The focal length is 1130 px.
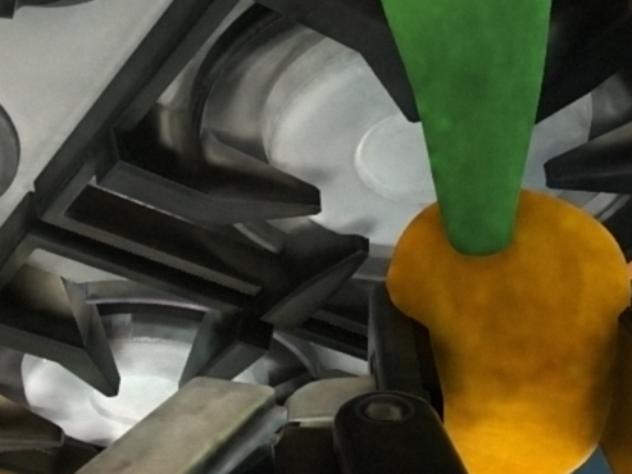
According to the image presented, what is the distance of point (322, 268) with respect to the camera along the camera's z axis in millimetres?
277

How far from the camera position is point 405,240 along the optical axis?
15.7 centimetres

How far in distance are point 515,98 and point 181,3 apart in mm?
104

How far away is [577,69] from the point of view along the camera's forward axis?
0.221 m

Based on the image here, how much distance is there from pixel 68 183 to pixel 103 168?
1.8cm

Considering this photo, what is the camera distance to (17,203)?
0.934 ft

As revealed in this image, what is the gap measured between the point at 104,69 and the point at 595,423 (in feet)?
0.459

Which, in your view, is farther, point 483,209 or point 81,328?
point 81,328

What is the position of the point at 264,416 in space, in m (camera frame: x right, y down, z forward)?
(-0.005, 0.019, 0.120)

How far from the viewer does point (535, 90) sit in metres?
0.143

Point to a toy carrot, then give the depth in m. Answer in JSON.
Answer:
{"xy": [532, 359], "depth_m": 0.146}

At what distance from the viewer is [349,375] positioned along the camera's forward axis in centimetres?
35.5

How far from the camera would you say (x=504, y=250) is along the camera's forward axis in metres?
0.148

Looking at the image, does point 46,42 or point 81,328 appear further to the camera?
point 81,328

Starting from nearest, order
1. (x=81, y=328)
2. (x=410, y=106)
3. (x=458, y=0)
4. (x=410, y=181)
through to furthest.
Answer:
(x=458, y=0) < (x=410, y=106) < (x=410, y=181) < (x=81, y=328)

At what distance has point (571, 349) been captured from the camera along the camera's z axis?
14.7 cm

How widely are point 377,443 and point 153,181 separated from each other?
0.140 meters

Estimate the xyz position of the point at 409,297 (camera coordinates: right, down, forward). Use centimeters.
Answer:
(1.3, 0.8, 15.3)
